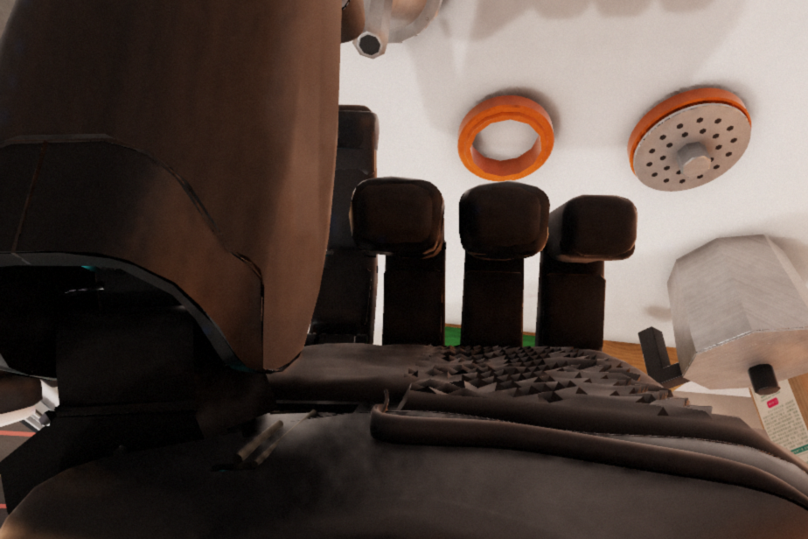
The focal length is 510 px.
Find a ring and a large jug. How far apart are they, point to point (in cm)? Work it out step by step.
Ring: at (501, 111), depth: about 22.0 cm
Large jug: at (720, 296), depth: about 28.6 cm
Difference in the image plane: about 15.3 cm
Depth difference = 28.6 - 22.0 = 6.6 cm
Distance = sqrt(difference in the image plane^2 + depth difference^2) = sqrt(15.3^2 + 6.6^2) = 16.7 cm
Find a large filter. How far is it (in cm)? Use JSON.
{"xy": [661, 163], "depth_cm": 23.9}
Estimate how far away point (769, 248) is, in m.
0.294
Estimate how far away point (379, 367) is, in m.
0.088
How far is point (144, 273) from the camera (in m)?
0.037
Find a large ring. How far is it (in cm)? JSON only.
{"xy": [706, 94], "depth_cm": 21.6}
